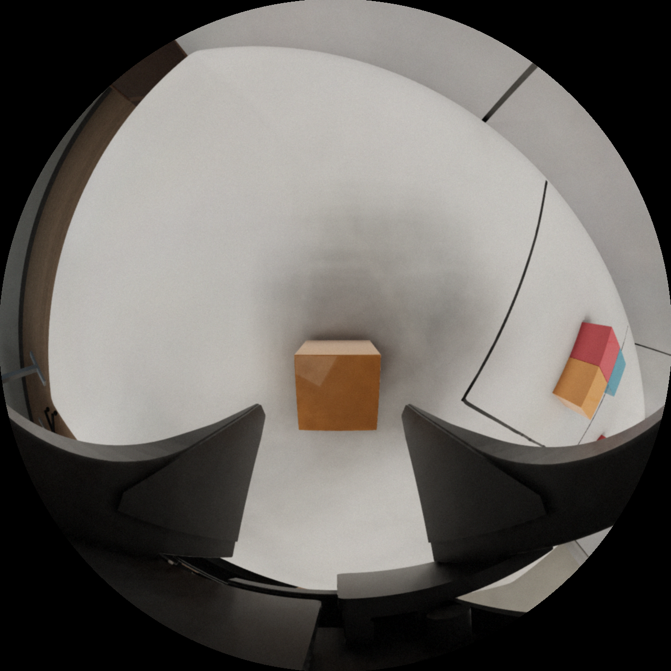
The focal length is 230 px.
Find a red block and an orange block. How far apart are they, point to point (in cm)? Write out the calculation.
Red block: pixel (587, 344), depth ~ 12.3 cm
Orange block: pixel (342, 374), depth ~ 10.6 cm
Gap in the image plane ~ 23.2 cm
Depth gap = 12.3 - 10.6 = 1.7 cm
Straight-line distance = sqrt(gap in the image plane**2 + depth gap**2) = sqrt(23.2**2 + 1.7**2) = 23.3 cm
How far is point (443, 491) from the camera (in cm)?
6.3
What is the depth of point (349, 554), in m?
0.180
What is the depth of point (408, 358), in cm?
14.5
